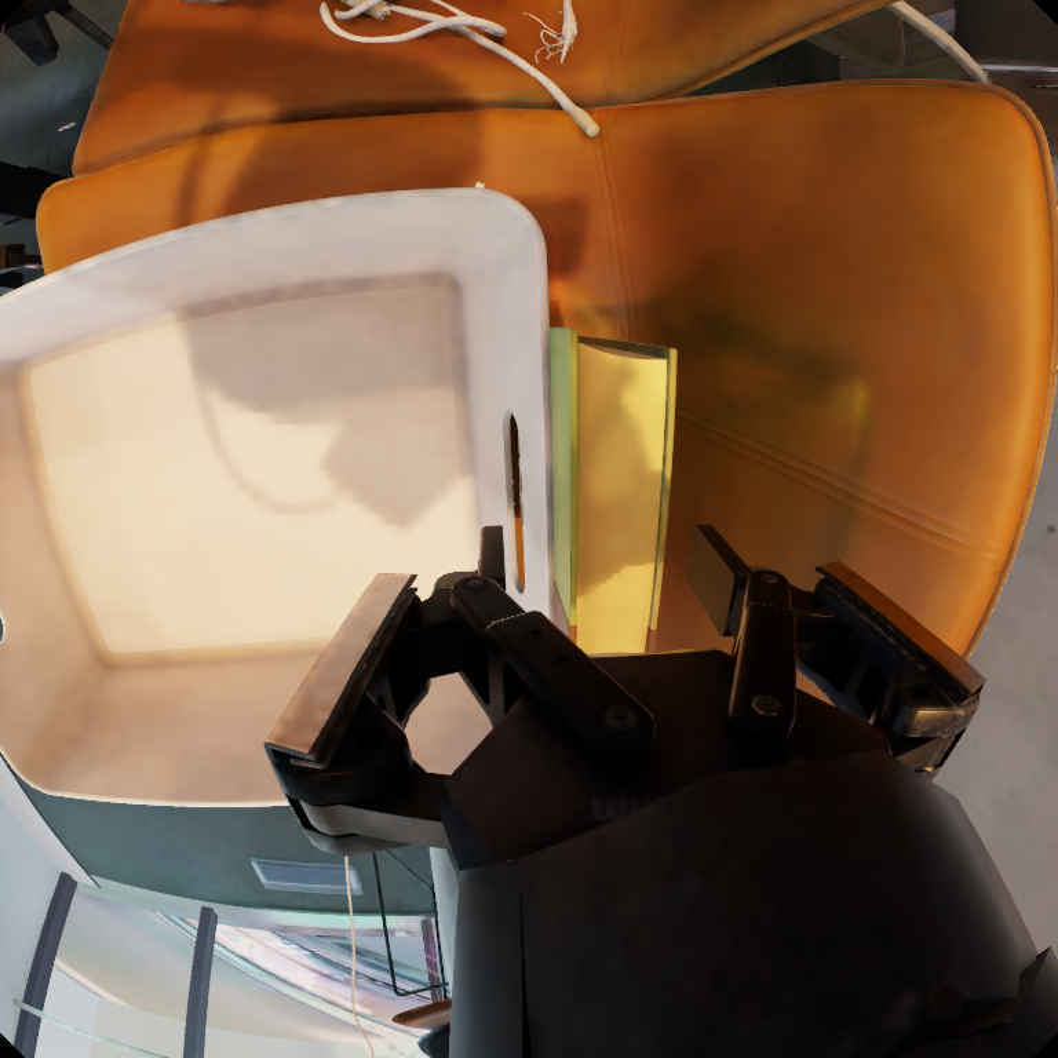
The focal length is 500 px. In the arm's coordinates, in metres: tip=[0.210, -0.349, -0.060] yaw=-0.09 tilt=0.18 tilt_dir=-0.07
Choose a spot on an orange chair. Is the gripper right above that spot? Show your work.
Orange chair: at (291, 58)
Spot straight below the gripper: (592, 536)
Offset right in the image ≈ -0.145 m
Offset up in the image ≈ 0.277 m
Image right, in the arm's axes = (cos(yaw), sin(yaw)) = (cos(-0.09), sin(-0.09)) = (0.996, -0.090)
Image up, in the arm's axes = (-sin(yaw), cos(yaw)) = (0.090, 0.996)
Move = offset right * image right + offset up * image up = -0.145 * (0.996, -0.090) + 0.277 * (0.090, 0.996) = (-0.119, 0.289) m
Goal = tip + move = (0.210, -0.349) + (-0.119, 0.289) = (0.091, -0.060) m
Length of the move = sqrt((-0.119)^2 + 0.289^2) = 0.313 m
Lined up (within 0.02 m)? 0.313 >= 0.02, so no
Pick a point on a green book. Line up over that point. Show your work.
Green book: at (591, 423)
Spot straight below the gripper: (592, 536)
Offset right in the image ≈ -0.002 m
Offset up in the image ≈ 0.041 m
Image right, in the arm's axes = (cos(yaw), sin(yaw)) = (cos(-0.09), sin(-0.09)) = (0.996, -0.090)
Image up, in the arm's axes = (-sin(yaw), cos(yaw)) = (0.090, 0.996)
Move = offset right * image right + offset up * image up = -0.002 * (0.996, -0.090) + 0.041 * (0.090, 0.996) = (0.002, 0.041) m
Goal = tip + move = (0.210, -0.349) + (0.002, 0.041) = (0.212, -0.308) m
Length of the move = sqrt(0.002^2 + 0.041^2) = 0.041 m
Lined up before the move (within 0.02 m)? 0.041 >= 0.02, so no
